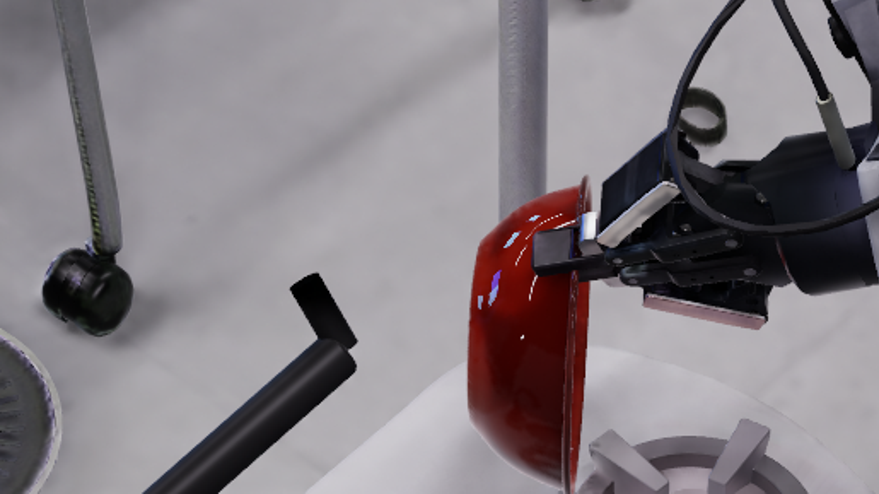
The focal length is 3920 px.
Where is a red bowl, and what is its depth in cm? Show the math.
Pixel: (533, 311)
Edge pixels: (521, 473), (534, 198)
Size in the image = sqrt((534 - 521)**2 + (473 - 198)**2) = 275 px
Real size ~ 13.2 cm
Depth = focal length * real size / size in the image = 3920 * 13.2 / 275 = 188.2 cm
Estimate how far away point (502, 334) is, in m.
1.848
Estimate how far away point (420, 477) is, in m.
2.054
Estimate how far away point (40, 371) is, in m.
2.695
